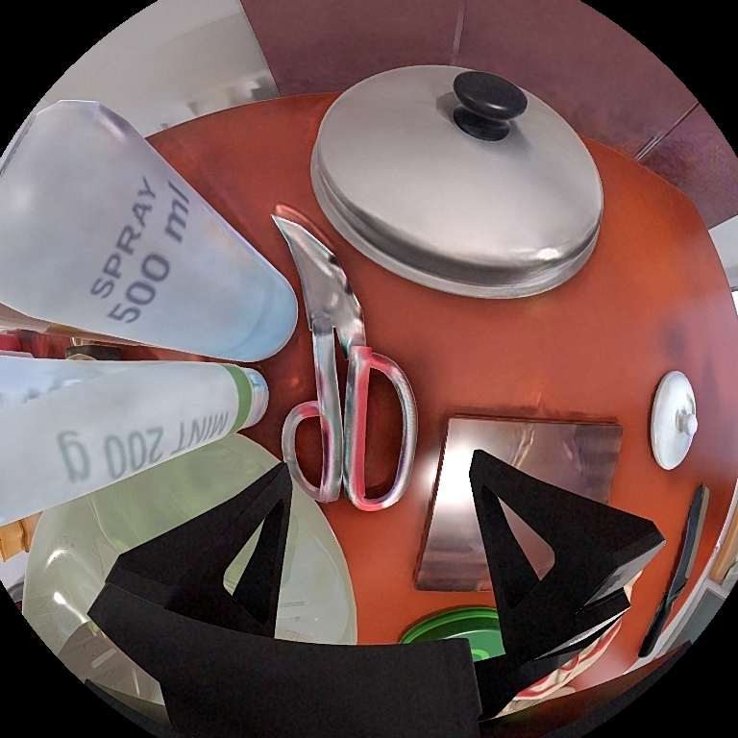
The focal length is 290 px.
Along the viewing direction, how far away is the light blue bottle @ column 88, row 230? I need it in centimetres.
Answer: Roughly 3.8 cm.
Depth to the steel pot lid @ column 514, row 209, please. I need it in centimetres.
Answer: Roughly 14.6 cm.
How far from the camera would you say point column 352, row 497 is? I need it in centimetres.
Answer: Roughly 16.7 cm.
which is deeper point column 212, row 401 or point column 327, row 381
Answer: Point column 327, row 381.
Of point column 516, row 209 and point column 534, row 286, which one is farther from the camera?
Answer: Point column 534, row 286.
